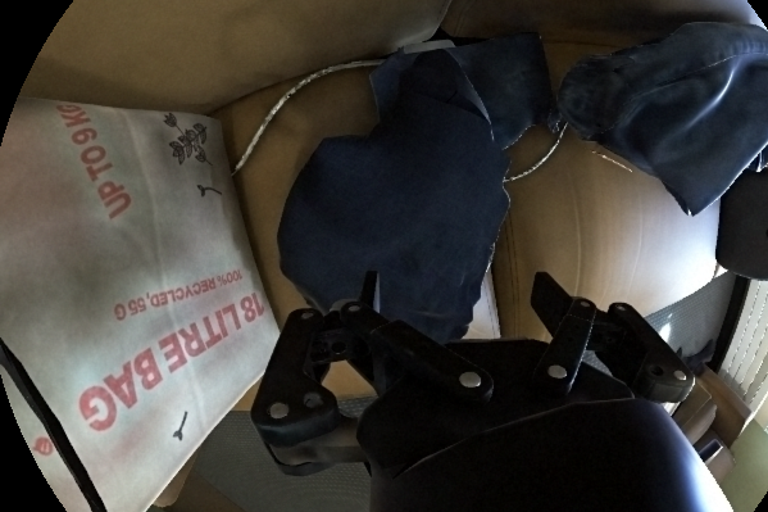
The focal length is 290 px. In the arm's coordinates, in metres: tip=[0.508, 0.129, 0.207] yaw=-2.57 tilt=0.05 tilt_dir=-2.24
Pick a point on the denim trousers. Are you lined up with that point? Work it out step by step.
Denim trousers: pixel (644, 110)
Going straight down, the gripper lands at: (432, 230)
Error right in the image ≈ 0.182 m
Error up in the image ≈ 0.134 m
Image right, in the arm's axes = (cos(yaw), sin(yaw)) = (cos(-2.57), sin(-2.57)) = (-0.841, -0.541)
Image up, in the arm's axes = (-sin(yaw), cos(yaw)) = (0.541, -0.841)
Move = error right × image right + error up × image up = 0.182 × (-0.841, -0.541) + 0.134 × (0.541, -0.841) = (-0.081, -0.211) m
Target = tip + move = (0.508, 0.129) + (-0.081, -0.211) = (0.427, -0.082) m
Length of the move = √((-0.081)² + (-0.211)²) = 0.226 m
Lined up (within 0.02 m)? 0.226 ≥ 0.02, so no
